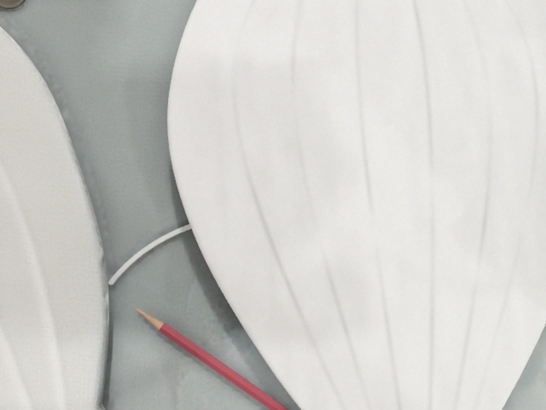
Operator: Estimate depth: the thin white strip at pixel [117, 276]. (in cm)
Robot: ~30.3 cm.
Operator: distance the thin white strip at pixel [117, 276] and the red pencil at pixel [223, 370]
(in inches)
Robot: ~3.2 in.
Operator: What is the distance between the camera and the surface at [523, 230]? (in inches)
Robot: ~11.8 in.
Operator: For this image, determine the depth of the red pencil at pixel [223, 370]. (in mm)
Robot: ~295 mm.
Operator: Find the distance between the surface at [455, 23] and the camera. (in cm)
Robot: ~30.7 cm.
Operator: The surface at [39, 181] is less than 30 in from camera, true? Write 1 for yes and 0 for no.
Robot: 1
